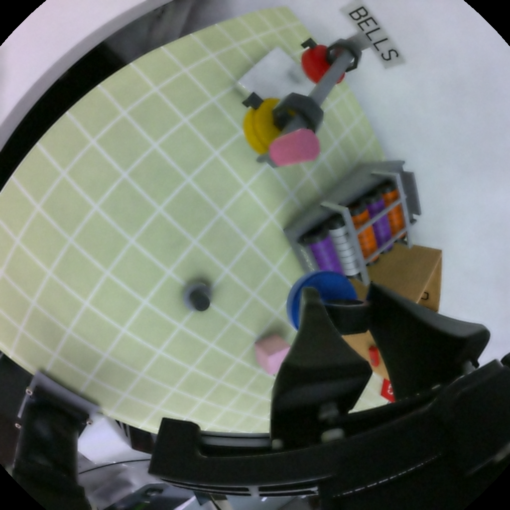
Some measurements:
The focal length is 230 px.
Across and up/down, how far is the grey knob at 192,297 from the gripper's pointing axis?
left 10.7 centimetres, down 5.0 centimetres
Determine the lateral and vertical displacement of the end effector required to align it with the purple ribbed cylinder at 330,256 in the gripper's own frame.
right 3.7 centimetres, down 3.0 centimetres
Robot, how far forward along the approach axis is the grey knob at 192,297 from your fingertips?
7.5 centimetres
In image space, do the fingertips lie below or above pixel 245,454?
above
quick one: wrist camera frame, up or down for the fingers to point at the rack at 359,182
up
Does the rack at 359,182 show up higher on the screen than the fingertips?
yes
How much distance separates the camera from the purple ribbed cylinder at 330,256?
24.5 centimetres
